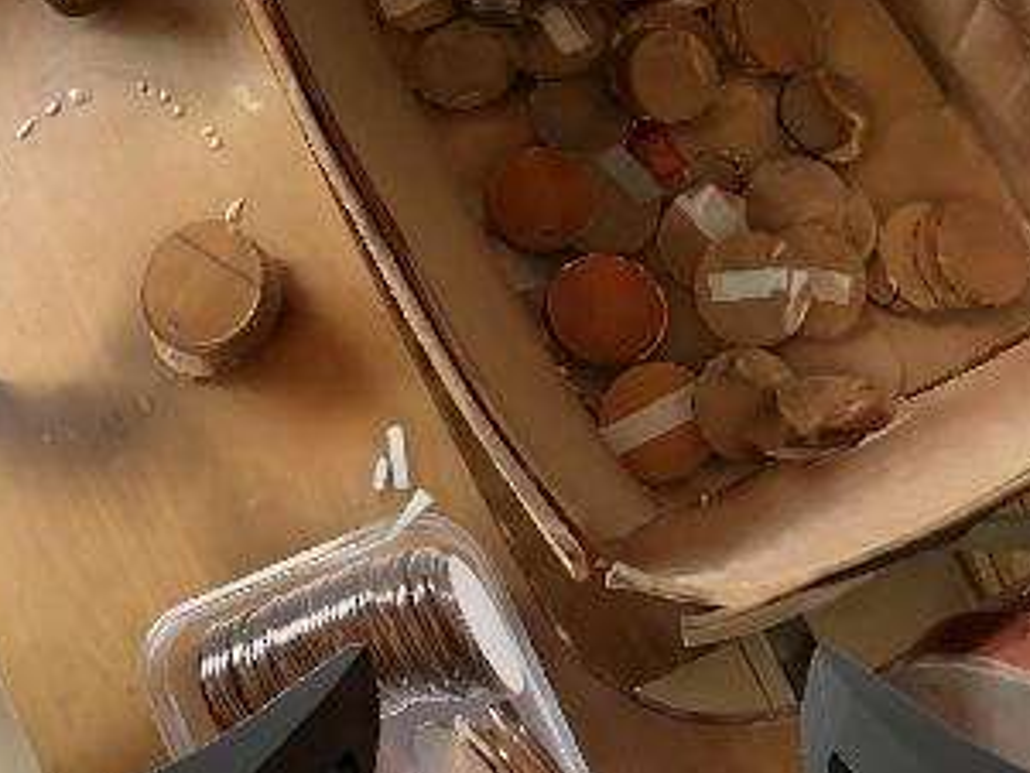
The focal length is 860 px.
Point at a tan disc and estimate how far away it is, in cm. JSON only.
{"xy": [983, 230], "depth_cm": 35.6}
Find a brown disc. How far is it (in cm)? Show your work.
Position in the image: (727, 408)
Edges: (725, 461), (753, 349)
Size in the image = sqrt((753 - 725)^2 + (461 - 349)^2) = 115 px
Actual size: about 4.9 cm
Distance from the camera = focal length * actual size / size in the image = 860 * 4.9 / 115 = 36.6 cm
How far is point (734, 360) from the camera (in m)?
0.35
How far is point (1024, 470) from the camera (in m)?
0.18
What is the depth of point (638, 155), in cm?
37.9
